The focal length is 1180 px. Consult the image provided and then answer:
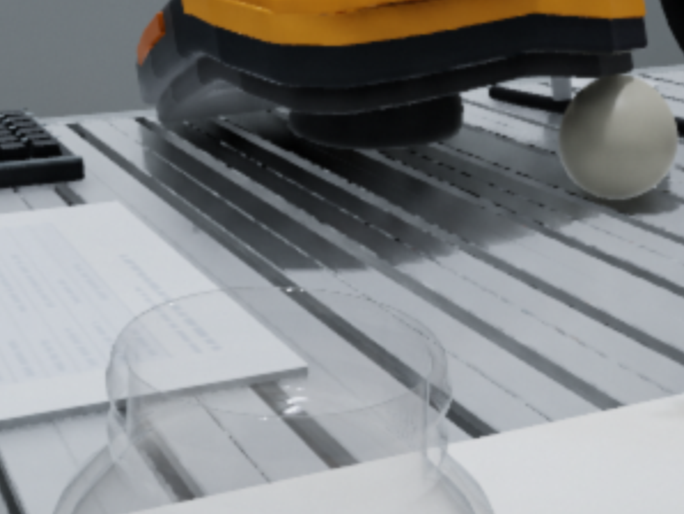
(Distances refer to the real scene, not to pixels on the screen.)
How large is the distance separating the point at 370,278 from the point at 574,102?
0.168 m

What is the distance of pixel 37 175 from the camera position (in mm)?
585

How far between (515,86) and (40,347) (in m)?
0.566

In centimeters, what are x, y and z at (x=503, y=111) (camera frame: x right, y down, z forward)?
(10.6, -9.6, 78.9)

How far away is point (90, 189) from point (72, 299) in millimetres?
171

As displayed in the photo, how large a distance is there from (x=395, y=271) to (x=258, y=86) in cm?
9.4

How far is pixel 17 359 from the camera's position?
0.370m

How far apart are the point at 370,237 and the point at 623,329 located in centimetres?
12.7

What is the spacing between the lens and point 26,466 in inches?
12.29

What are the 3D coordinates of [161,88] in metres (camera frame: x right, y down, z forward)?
(-0.099, -0.093, 0.640)

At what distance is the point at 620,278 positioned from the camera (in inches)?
18.48

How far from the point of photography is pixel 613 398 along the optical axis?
0.366 meters

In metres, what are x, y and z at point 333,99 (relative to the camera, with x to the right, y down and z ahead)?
(-0.003, -0.062, 0.465)

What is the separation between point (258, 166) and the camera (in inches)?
24.95

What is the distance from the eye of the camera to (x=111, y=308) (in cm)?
41.5

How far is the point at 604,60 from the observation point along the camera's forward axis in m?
0.560

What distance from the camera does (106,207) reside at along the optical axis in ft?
1.766

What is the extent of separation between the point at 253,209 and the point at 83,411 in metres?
0.225
